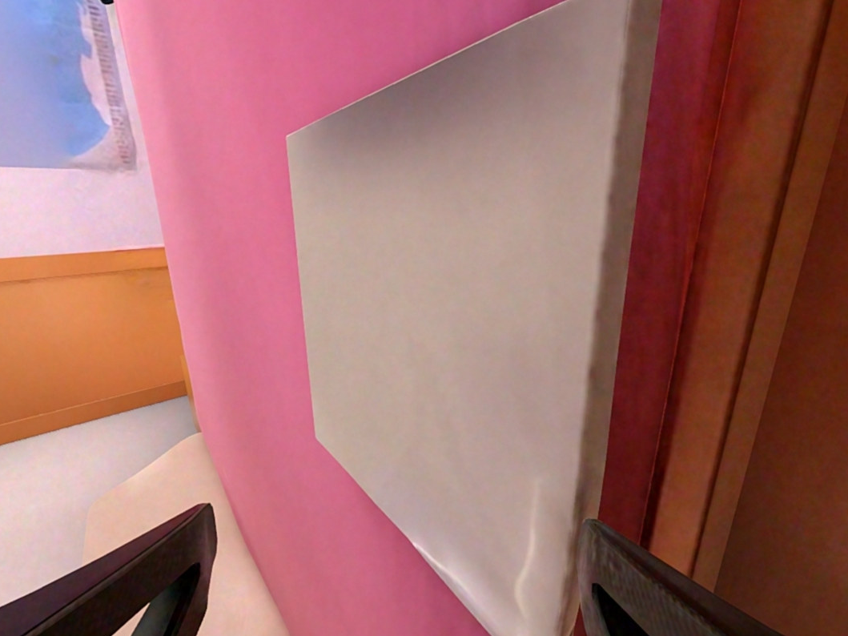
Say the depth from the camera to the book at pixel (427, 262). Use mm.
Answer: Seen from the camera, the book lies at a depth of 165 mm.
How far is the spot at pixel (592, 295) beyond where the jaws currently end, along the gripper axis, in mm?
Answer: Along where the gripper points, the separation between its tips and the spot at pixel (592, 295) is 39 mm.
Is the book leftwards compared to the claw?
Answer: nope
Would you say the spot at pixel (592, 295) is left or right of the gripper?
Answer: From the hand's current position, the spot at pixel (592, 295) is to the right.
